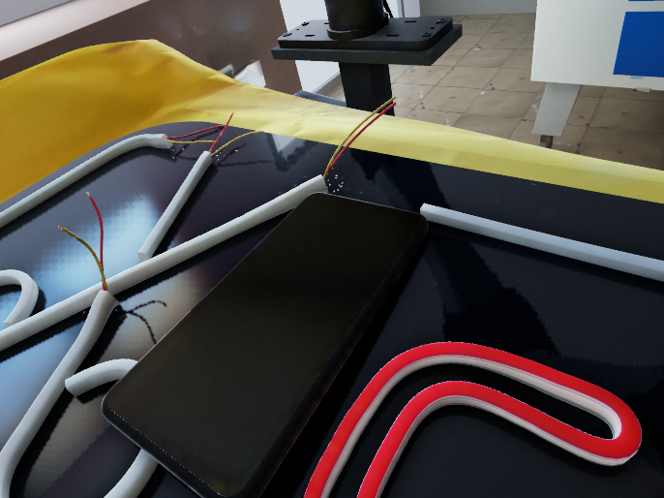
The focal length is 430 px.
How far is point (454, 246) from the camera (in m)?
0.220
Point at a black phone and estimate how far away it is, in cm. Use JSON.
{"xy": [233, 356], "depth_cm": 17.8}
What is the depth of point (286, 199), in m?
0.270
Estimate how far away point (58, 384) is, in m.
0.197
